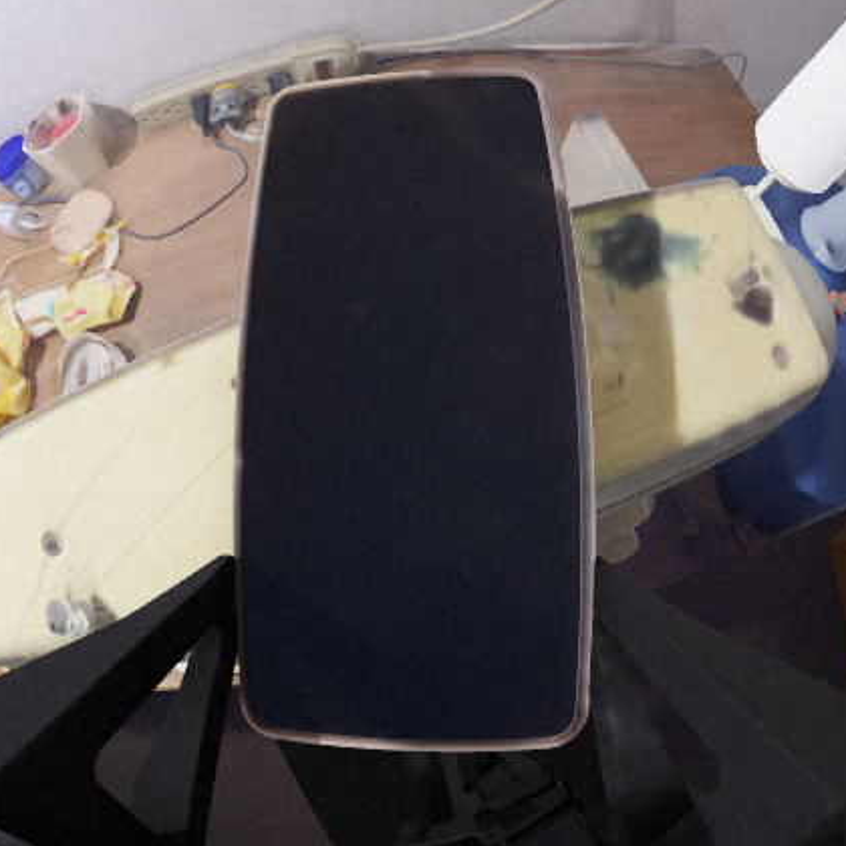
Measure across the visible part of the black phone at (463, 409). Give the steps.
Real size ≈ 7.7 cm
Endpoints: (234, 409), (592, 409)
Apparent size = 592 - 234 = 358 px
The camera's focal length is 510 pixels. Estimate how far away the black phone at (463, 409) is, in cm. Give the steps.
Distance from the camera = focal length · real size / apparent size = 510 · 7.7 / 358 = 11.0 cm
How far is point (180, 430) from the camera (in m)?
0.139
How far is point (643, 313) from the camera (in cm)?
14.2
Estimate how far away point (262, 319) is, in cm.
11.3
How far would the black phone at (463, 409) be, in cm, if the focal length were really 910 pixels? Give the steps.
Distance from the camera = focal length · real size / apparent size = 910 · 7.7 / 358 = 19.6 cm
